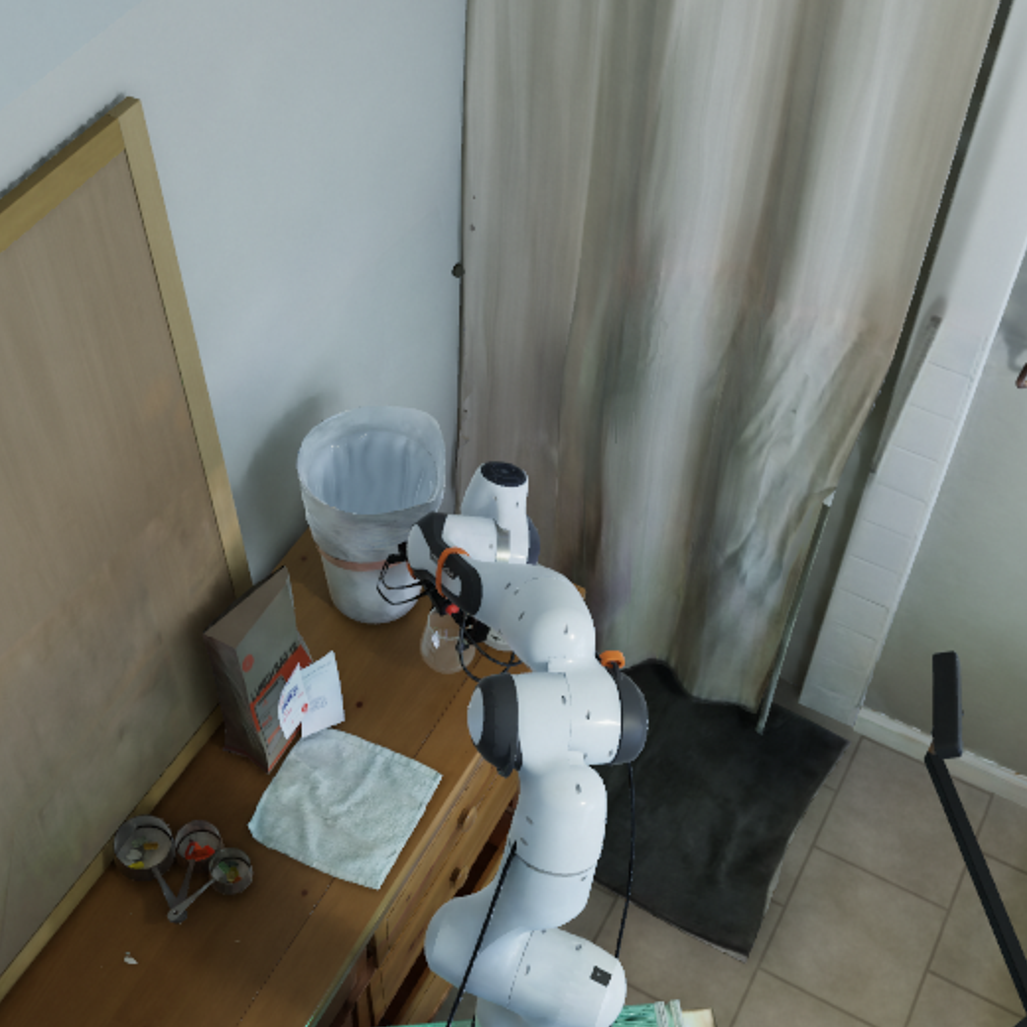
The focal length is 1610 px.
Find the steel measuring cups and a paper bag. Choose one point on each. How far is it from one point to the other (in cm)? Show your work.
Steel measuring cups: at (209, 832), depth ≈ 242.7 cm
Paper bag: at (271, 679), depth ≈ 241.7 cm
Difference across the image ≈ 25.2 cm
Depth difference = 242.7 - 241.7 = 1.0 cm
Total distance = √(difference across the image² + depth difference²) = √(25.2² + 1.0²) = 25.2 cm
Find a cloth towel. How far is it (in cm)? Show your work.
Position in the image: (326, 817)
Opposite edges: (278, 772), (408, 837)
Size in the image = √((408 - 278)² + (837 - 772)²) = 145 px
Real size ≈ 23.3 cm
Depth = focal length · real size / size in the image = 1610 · 23.3 / 145 = 258.7 cm
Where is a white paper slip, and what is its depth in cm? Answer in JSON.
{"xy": [332, 714], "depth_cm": 255.5}
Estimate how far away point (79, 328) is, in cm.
193.0
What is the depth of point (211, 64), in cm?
205.6
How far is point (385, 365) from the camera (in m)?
2.947
